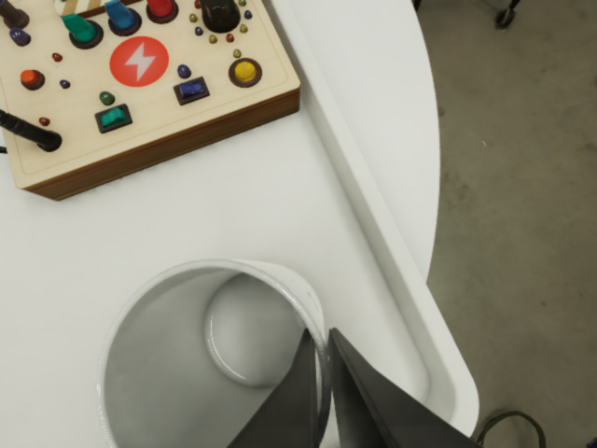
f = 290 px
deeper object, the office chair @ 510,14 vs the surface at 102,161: the office chair @ 510,14
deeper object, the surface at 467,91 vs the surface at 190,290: the surface at 467,91
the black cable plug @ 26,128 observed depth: 6.5 inches
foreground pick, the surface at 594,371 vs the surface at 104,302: the surface at 104,302
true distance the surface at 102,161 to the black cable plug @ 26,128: 1.5 inches
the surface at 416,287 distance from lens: 6.8 inches
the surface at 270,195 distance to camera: 8.3 inches
